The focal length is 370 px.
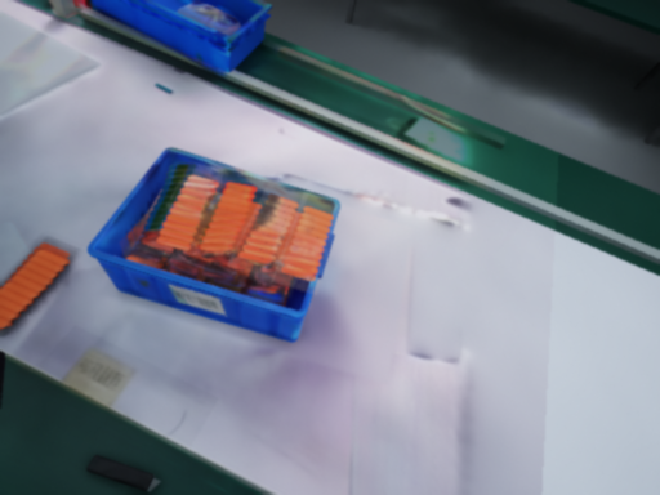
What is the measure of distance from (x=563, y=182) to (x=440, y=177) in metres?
0.44

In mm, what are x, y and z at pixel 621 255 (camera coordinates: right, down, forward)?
(839, 24, 1055)

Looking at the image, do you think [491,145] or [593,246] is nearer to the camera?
[593,246]

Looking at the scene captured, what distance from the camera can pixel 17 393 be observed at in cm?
61.2

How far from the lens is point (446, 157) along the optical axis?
1.16m

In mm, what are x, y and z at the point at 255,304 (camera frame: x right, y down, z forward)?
(-126, 97, 624)

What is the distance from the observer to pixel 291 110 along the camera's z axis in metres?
1.15

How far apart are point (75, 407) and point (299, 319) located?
40.1 cm

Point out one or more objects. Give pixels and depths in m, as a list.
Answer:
- black utility knife [141,480]: 0.567 m
- blue bin [249,311]: 0.663 m

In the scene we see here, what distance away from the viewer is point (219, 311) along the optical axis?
701 mm

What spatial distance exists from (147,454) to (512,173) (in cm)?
120.0

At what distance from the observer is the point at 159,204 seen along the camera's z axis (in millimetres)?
720

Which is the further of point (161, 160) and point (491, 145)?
point (491, 145)

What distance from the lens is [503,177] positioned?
1157 millimetres

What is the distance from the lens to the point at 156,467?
1.940ft

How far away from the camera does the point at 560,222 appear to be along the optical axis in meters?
1.09

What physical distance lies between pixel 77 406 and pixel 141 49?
108.6 centimetres
